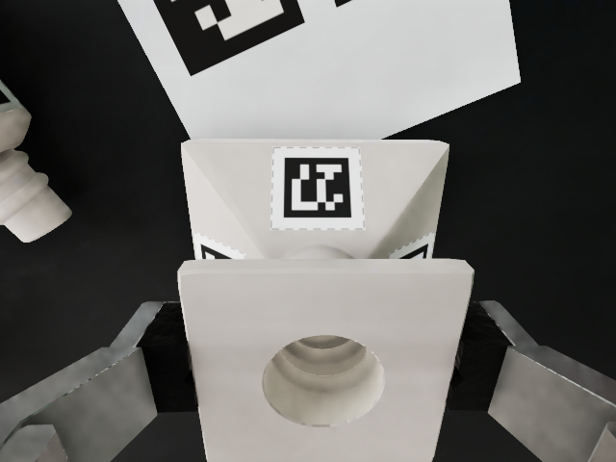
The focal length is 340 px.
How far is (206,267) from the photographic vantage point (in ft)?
0.198

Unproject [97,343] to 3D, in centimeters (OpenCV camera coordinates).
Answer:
(-11.2, 6.0, 17.9)

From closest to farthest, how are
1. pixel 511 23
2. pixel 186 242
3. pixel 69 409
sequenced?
pixel 69 409, pixel 511 23, pixel 186 242

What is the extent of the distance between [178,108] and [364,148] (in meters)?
0.079

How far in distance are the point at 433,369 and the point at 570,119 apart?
5.16 inches

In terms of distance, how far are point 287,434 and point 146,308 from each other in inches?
1.67

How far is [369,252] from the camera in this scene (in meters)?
0.092

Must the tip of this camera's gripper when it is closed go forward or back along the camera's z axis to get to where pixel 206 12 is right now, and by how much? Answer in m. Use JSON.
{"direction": "forward", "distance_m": 0.037}

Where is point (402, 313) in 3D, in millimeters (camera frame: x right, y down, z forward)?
(18, 16, 63)

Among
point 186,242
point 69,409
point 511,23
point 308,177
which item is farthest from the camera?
point 186,242

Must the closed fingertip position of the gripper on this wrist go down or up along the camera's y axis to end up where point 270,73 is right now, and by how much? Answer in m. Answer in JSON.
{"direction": "up", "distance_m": 0.084}

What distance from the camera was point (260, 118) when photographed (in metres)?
0.136

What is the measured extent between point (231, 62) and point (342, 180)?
70 mm

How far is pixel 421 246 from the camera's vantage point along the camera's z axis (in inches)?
4.31

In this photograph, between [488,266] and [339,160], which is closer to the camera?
[339,160]

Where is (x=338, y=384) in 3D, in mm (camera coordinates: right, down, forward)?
(7, 38, 83)

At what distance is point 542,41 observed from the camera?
0.127 meters

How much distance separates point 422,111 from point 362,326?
0.104 m

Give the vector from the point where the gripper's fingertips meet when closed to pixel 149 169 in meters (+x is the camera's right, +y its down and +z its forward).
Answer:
(-0.071, -0.049, 0.059)

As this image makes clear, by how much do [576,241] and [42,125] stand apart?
0.793 feet

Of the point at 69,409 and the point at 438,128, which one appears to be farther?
the point at 438,128

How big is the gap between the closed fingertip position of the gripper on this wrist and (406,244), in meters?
0.038

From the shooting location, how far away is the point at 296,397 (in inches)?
3.15

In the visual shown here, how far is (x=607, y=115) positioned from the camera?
0.138 m

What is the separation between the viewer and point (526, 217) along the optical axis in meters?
0.155

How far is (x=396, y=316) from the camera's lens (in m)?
0.064

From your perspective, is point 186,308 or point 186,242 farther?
point 186,242
